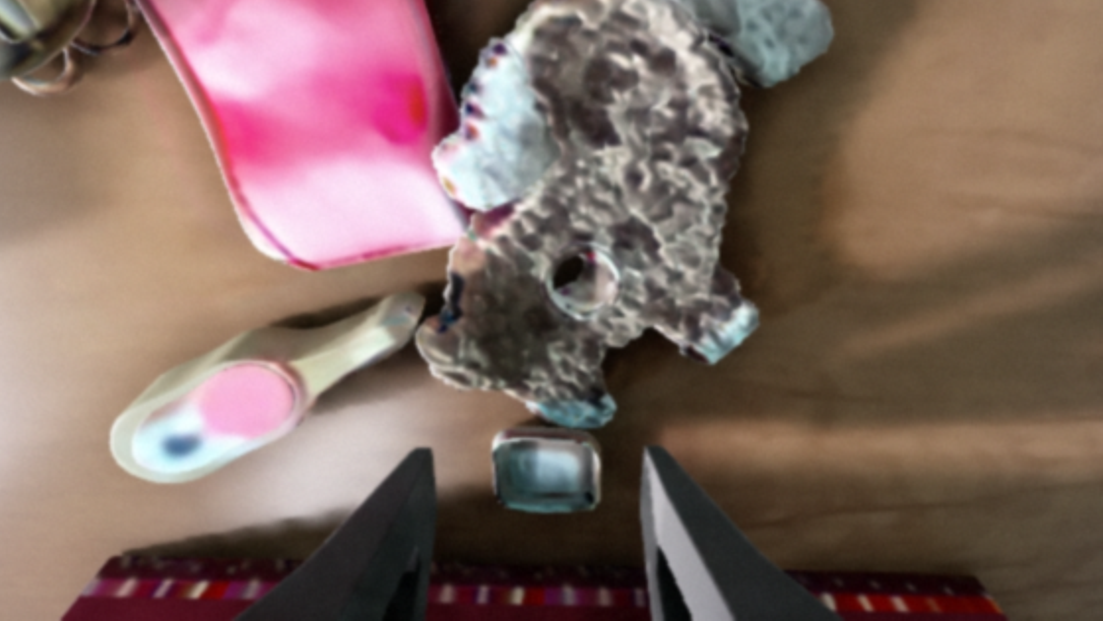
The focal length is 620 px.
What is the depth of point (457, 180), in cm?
8.9
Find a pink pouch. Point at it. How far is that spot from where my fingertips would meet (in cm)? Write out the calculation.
Where the fingertips would meet: pixel (538, 475), depth ≈ 10.6 cm
Pink pouch: pixel (331, 34), depth ≈ 8.1 cm
Ahead = object depth − fingertip depth = 8.1 − 10.6 = -2.5 cm
Right of the fingertips ≈ -2.6 cm
Down from the fingertips ≈ -6.7 cm
Total distance = √(ahead² + right² + down²) = √((-2.5)² + (-2.6)² + (-6.7)²) = 7.6 cm
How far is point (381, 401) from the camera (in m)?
0.114
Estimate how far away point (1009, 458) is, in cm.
12.0
